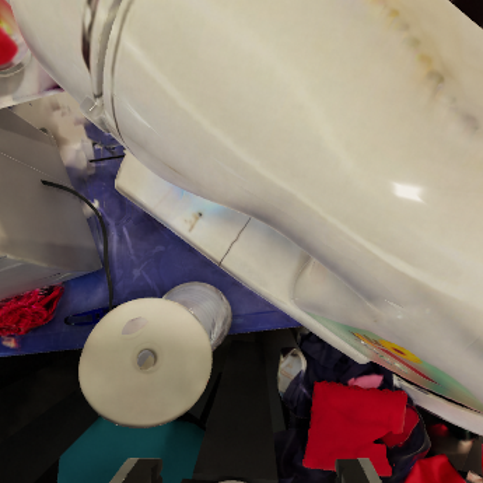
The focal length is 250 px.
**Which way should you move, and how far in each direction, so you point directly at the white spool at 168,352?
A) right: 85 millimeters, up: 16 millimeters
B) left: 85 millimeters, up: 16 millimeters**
B)

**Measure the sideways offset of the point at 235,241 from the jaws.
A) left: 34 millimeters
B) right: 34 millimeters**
A)

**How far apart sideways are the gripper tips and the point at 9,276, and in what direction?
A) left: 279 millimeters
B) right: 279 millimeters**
A)

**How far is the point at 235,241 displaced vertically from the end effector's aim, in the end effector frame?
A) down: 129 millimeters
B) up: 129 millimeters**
B)

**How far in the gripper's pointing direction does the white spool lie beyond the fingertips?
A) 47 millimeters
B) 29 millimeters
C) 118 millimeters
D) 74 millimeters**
C)

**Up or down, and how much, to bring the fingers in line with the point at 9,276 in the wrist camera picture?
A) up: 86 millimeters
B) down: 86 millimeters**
A)

